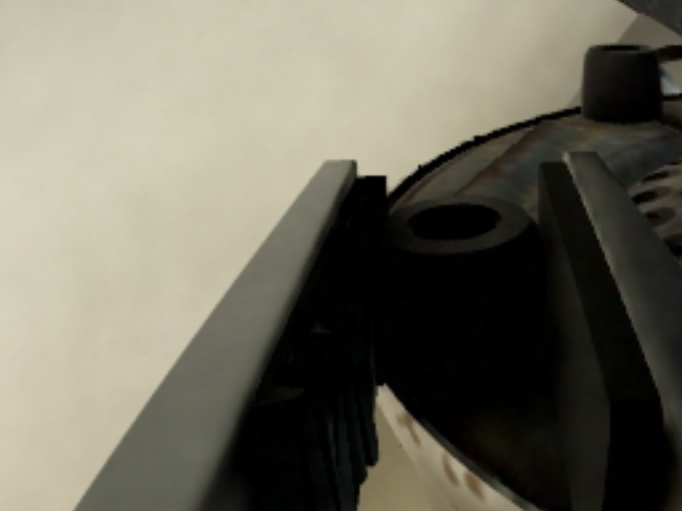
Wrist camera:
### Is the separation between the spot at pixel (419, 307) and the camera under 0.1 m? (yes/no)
yes

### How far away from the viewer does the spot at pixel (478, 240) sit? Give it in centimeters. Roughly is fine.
7 cm

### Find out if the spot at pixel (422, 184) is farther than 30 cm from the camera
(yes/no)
no

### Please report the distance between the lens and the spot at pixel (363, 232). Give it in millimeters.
65 mm

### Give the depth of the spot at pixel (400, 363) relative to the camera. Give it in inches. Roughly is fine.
3 in

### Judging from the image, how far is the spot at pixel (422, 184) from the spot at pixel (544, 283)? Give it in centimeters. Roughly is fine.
7 cm

